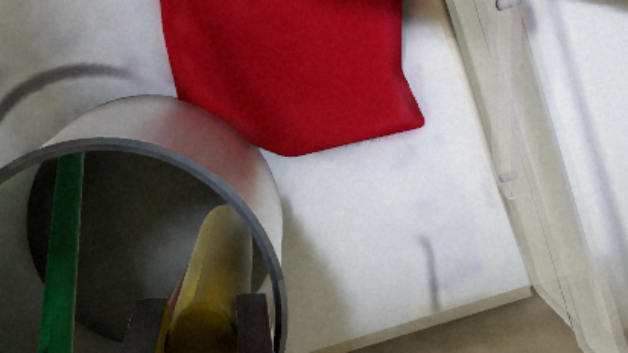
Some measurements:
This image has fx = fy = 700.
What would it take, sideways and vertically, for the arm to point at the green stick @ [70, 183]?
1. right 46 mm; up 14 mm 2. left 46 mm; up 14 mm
2
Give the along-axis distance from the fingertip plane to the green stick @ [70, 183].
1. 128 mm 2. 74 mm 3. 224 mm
2
